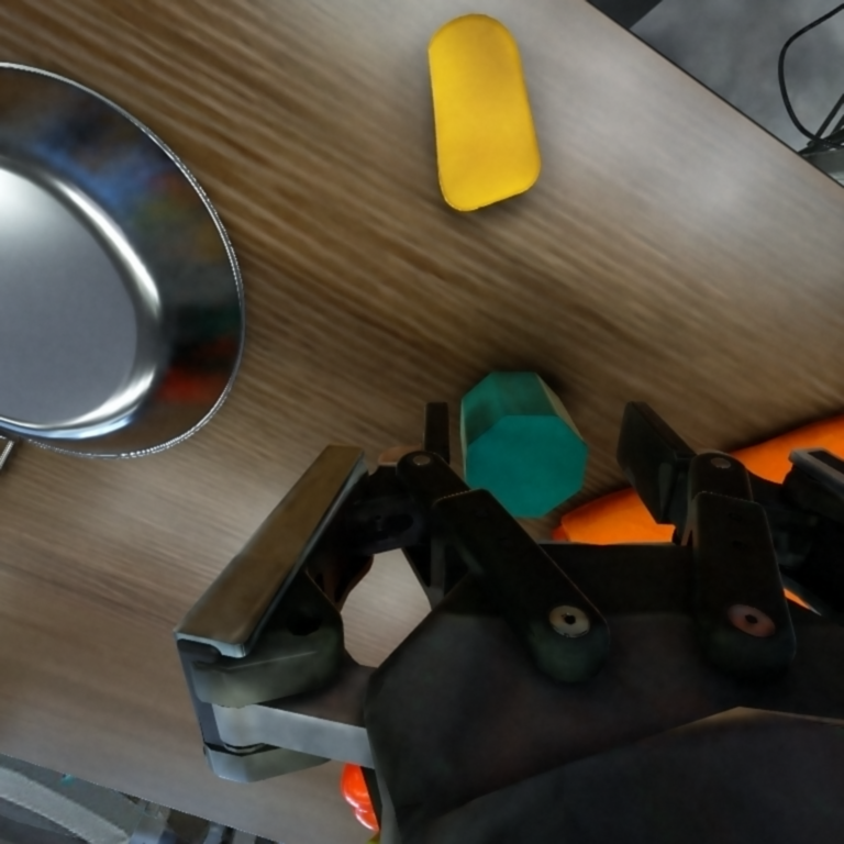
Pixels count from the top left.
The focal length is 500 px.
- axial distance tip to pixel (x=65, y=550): 24 mm
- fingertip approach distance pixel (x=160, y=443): 22 mm
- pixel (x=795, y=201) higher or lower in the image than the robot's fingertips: higher
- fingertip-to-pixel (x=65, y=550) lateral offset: 202 mm left
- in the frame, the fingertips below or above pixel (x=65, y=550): above
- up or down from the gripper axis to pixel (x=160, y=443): down
